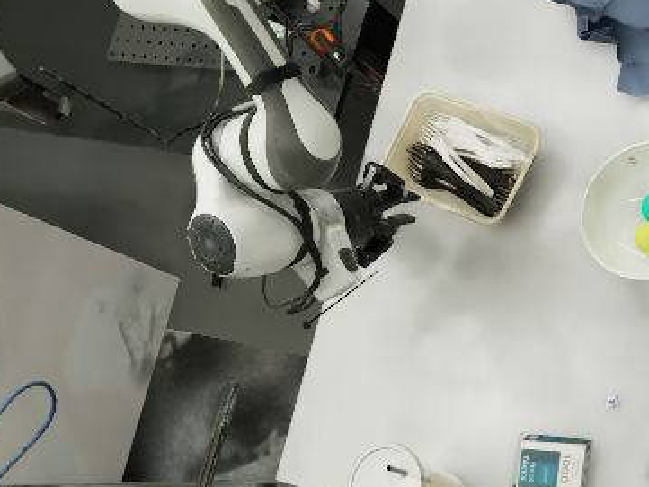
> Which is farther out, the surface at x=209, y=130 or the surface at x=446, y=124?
Looks like the surface at x=446, y=124.
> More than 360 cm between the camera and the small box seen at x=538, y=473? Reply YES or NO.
NO
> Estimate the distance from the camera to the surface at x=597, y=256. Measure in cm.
About 149 cm.
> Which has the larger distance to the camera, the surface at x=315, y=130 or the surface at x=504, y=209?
The surface at x=504, y=209, by depth.
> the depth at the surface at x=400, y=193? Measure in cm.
Its depth is about 156 cm.
